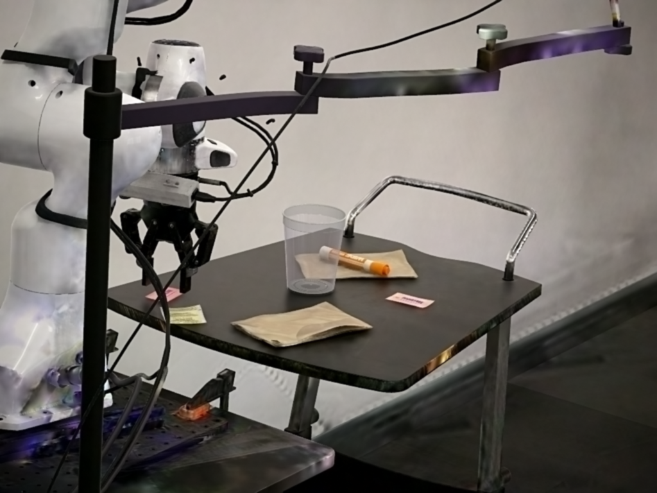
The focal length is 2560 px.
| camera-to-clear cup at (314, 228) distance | 359 centimetres |
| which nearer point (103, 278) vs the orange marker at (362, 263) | Point (103, 278) |
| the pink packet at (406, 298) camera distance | 364 centimetres |
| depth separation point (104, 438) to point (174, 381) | 180 centimetres |
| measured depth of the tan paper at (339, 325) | 351 centimetres |
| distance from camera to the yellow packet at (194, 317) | 352 centimetres |
